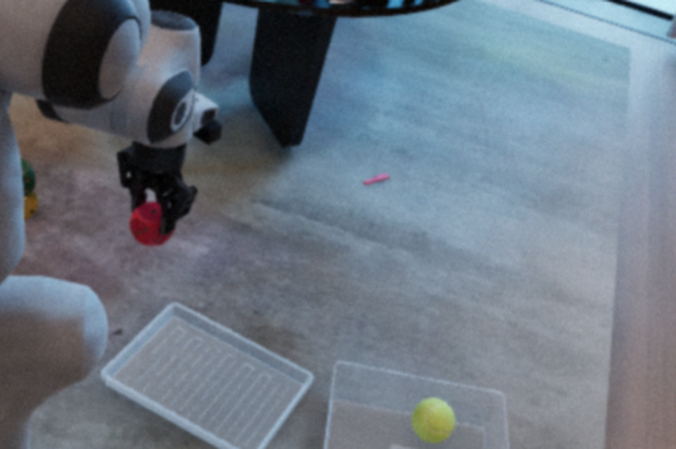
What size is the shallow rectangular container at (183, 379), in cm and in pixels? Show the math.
True span ≈ 25.7 cm
Edges: (134, 337), (284, 421)
Apparent span = √((284 - 134)² + (421 - 337)²) = 172 px
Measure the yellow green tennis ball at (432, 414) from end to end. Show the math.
True span ≈ 6.1 cm
Edges: (432, 397), (432, 442)
Apparent span = 442 - 397 = 45 px
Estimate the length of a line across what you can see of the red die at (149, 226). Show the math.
True span ≈ 6.6 cm
Edges: (138, 207), (160, 245)
Apparent span = √((160 - 138)² + (245 - 207)²) = 44 px
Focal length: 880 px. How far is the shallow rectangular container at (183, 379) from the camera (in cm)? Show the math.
Depth = focal length · true span / apparent span = 880 · 25.7 / 172 = 131.5 cm
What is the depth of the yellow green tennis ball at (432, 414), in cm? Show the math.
Depth = focal length · true span / apparent span = 880 · 6.1 / 45 = 119.3 cm
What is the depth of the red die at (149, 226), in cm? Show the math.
Depth = focal length · true span / apparent span = 880 · 6.6 / 44 = 132.0 cm
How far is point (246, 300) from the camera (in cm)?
143.4
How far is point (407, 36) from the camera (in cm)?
232.4
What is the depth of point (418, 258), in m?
1.61
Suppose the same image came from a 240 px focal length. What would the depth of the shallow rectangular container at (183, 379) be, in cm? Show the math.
Depth = focal length · true span / apparent span = 240 · 25.7 / 172 = 35.9 cm
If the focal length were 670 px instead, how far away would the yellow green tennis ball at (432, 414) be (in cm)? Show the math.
Depth = focal length · true span / apparent span = 670 · 6.1 / 45 = 90.8 cm
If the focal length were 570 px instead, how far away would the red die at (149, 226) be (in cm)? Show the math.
Depth = focal length · true span / apparent span = 570 · 6.6 / 44 = 85.5 cm
